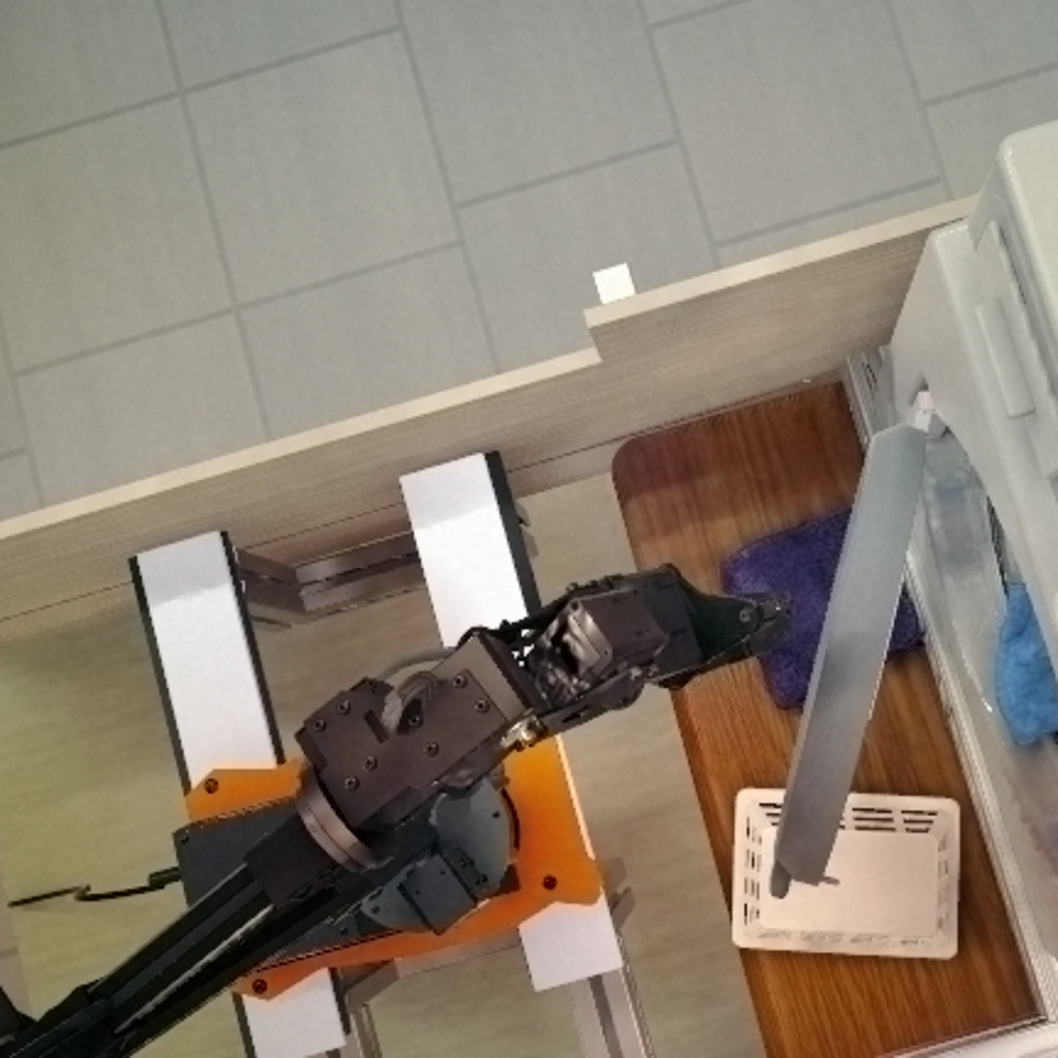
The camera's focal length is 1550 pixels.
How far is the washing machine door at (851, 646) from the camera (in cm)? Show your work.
Real size ≈ 23.4 cm
Opposite edges: (802, 883), (899, 423)
Apparent size = √((899 - 802)² + (883 - 423)²) = 470 px
Distance = focal length × real size / apparent size = 1550 × 23.4 / 470 = 77.2 cm
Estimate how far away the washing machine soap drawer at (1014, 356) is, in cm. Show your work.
Real size ≈ 10.0 cm
Opposite edges: (979, 247), (1054, 477)
Apparent size = √((1054 - 979)² + (477 - 247)²) = 242 px
Distance = focal length × real size / apparent size = 1550 × 10.0 / 242 = 64.0 cm
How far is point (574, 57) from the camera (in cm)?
201.4
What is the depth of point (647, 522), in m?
1.058
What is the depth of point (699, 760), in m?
1.037
